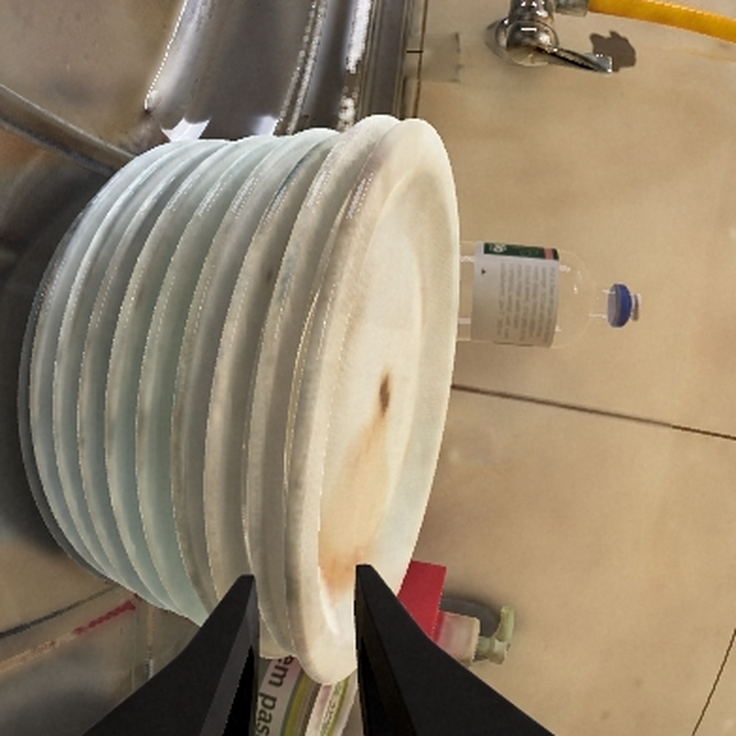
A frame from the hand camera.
Who is nearer to the camera, the spot at pixel (360, 415) or the clear bottle at (512, 290)?
Answer: spot at pixel (360, 415)
Camera-to-tap at (529, 0) range? (in cm) Just the number.
Answer: 34
What's farther from the viewpoint: the spot at pixel (0, 467) or the spot at pixel (221, 288)?
Answer: spot at pixel (0, 467)
Give me the range from the camera to the spot at pixel (317, 100). (in cm) Just the number.
Answer: 38
For this image, determine the depth of the spot at pixel (296, 450). (in cm) Just the number.
Answer: 11
Give the depth of the spot at pixel (108, 160) relative to the camera. (in cm) Just the number.
Answer: 20
The spot at pixel (317, 100) and the clear bottle at (512, 290): distance? (in cm) Just the number.
Answer: 21
how far the tap at (529, 0) from the spot at pixel (108, 160)
(in cm) Just the number.
Answer: 32
